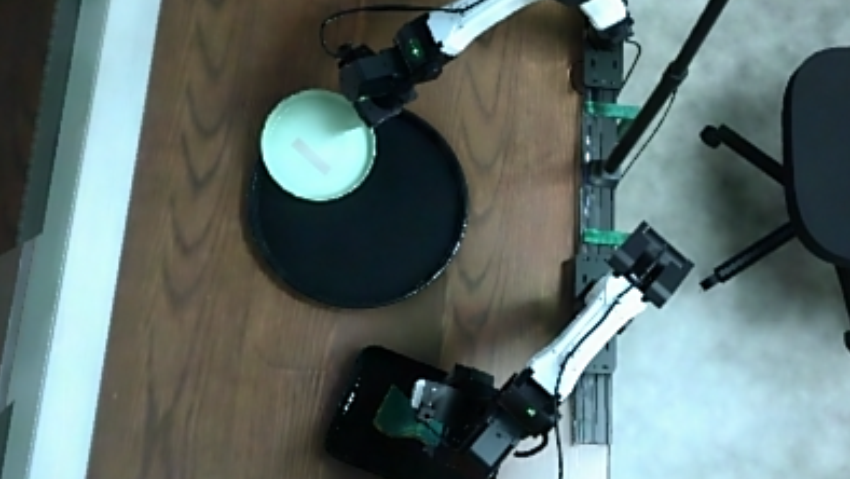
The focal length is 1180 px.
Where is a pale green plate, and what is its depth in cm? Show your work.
Pixel: (324, 156)
Opposite edges: (278, 104), (357, 184)
Apparent span = sqrt((357 - 278)^2 + (184 - 104)^2) = 112 px
Real span ≈ 18.6 cm
Depth = focal length * real span / apparent span = 1180 * 18.6 / 112 = 196.0 cm
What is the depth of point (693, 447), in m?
2.681
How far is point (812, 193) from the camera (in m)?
2.386
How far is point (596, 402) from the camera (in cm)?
191.4
